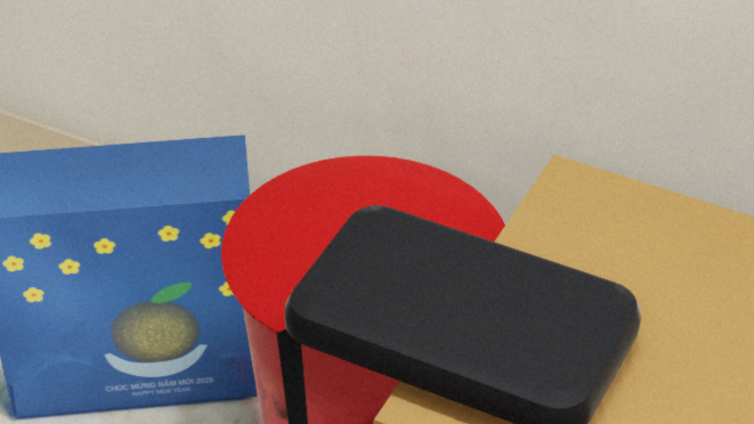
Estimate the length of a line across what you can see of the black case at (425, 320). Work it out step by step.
Real size ≈ 42.2 cm
Edges: (285, 323), (640, 317)
Apparent size = √((640 - 285)² + (323 - 317)²) = 355 px
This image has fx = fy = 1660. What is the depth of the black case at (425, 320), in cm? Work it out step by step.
Depth = focal length · real size / apparent size = 1660 · 42.2 / 355 = 197.3 cm
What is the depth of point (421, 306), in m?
1.972
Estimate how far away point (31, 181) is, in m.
2.406
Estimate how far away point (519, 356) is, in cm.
191.2
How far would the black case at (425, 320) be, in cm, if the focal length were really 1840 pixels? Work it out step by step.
Depth = focal length · real size / apparent size = 1840 · 42.2 / 355 = 218.7 cm
